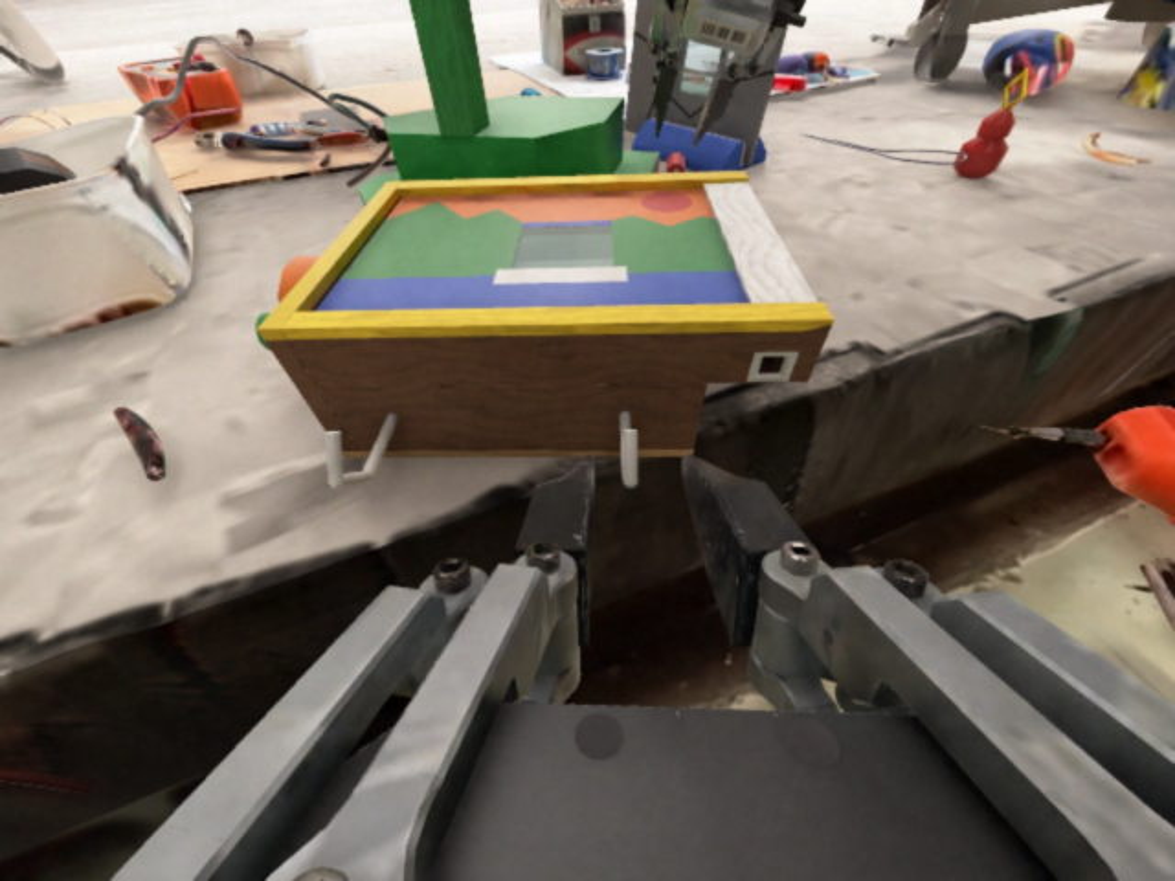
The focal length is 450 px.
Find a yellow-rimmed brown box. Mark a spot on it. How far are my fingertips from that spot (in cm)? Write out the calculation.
Where the fingertips would meet: at (638, 463), depth ≈ 13.5 cm
Yellow-rimmed brown box: at (658, 388), depth ≈ 15.8 cm
Ahead = object depth - fingertip depth = 15.8 - 13.5 = 2.3 cm
Right of the fingertips ≈ 1.0 cm
Down from the fingertips ≈ -2.5 cm
Total distance = √(ahead² + right² + down²) = √(2.3² + 1.0² + (-2.5)²) = 3.5 cm
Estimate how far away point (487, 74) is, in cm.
71.5
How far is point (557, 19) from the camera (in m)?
0.642
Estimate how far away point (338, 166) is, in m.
0.436
